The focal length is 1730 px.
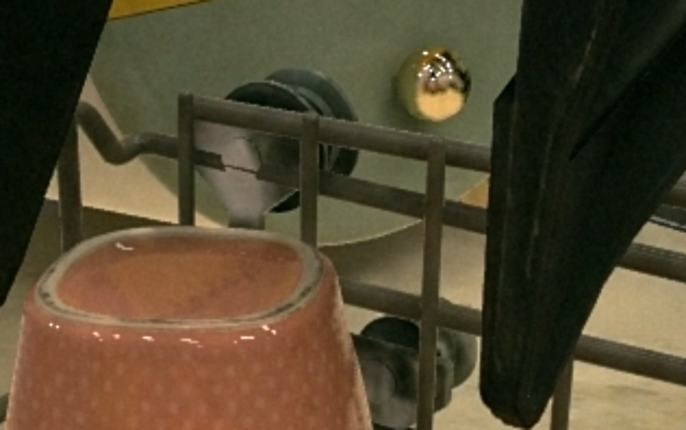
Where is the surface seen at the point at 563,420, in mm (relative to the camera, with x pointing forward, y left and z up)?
(338, -43, -40)

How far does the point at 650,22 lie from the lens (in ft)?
0.806

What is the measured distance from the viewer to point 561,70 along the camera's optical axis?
0.224 meters

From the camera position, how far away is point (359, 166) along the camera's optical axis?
1.615 feet

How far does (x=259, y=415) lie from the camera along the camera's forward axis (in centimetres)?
23.8

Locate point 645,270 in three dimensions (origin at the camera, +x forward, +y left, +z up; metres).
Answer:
(0.321, -0.055, -0.010)

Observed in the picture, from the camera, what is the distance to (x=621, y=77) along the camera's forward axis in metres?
0.243

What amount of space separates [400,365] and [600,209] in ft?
0.357

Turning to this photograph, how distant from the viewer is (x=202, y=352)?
0.236 meters

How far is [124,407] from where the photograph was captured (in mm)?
238

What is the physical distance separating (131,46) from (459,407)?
0.411 feet

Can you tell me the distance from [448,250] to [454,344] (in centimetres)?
18.3

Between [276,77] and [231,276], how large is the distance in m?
0.126

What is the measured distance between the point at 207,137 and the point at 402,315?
5.7 cm

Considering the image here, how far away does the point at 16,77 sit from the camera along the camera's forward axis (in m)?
0.284

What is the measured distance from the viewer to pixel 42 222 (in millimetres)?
572

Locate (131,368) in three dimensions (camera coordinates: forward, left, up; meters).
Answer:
(0.237, 0.029, -0.021)
